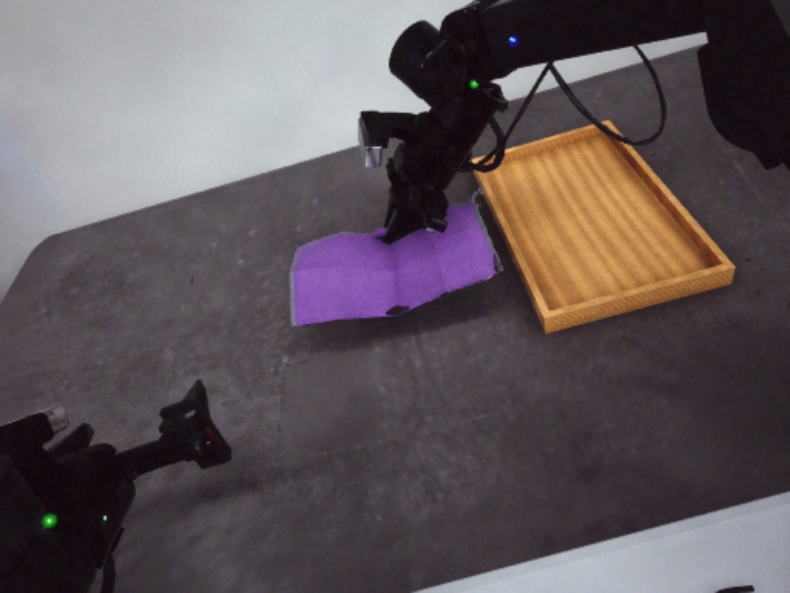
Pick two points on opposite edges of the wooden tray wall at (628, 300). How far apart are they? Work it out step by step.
Actual size ≈ 19.2 cm
Opposite edges: (552, 321), (734, 272)
Size in the image = √((734 − 552)² + (321 − 272)²) = 188 px
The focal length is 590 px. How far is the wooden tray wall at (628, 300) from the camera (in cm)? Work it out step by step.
Depth = focal length × actual size / size in the image = 590 × 19.2 / 188 = 60.3 cm
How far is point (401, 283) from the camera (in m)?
0.615
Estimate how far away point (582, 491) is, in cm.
50.5
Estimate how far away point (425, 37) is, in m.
0.554
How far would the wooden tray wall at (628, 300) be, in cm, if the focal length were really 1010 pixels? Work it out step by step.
Depth = focal length × actual size / size in the image = 1010 × 19.2 / 188 = 103.1 cm
